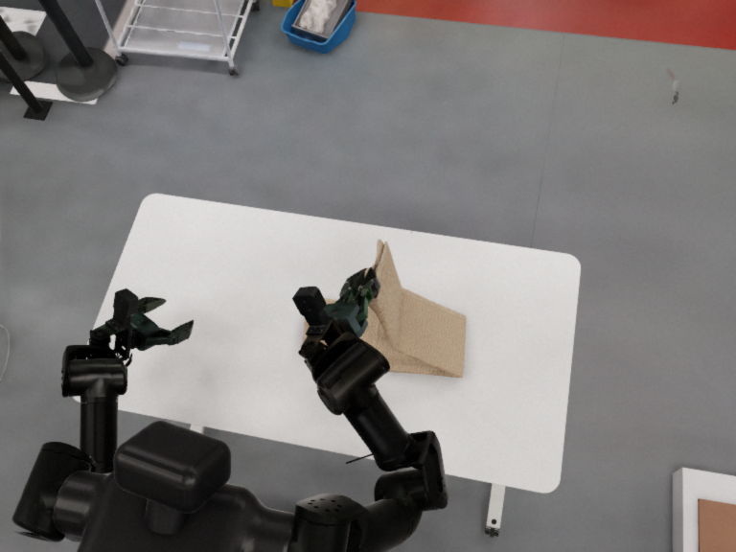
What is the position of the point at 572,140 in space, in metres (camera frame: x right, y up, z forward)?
(0.823, 0.546, 2.986)

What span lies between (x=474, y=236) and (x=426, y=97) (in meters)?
0.695

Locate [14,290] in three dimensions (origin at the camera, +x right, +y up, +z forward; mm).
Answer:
(-1366, -57, 2870)

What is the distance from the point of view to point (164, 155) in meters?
3.101

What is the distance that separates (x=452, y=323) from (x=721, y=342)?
1.291 metres

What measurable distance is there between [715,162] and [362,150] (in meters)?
1.385

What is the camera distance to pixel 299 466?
2.494m

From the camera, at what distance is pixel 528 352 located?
178.9cm

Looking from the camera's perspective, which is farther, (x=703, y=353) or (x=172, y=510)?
(x=703, y=353)

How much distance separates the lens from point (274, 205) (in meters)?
2.954

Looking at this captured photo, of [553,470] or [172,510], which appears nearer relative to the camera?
[172,510]

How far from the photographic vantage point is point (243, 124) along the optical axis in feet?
10.313

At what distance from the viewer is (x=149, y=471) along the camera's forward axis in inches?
40.97

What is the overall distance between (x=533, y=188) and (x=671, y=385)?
35.31 inches

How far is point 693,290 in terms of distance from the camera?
2665 millimetres

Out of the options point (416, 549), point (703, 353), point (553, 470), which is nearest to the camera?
point (553, 470)

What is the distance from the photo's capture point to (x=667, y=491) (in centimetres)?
237.3
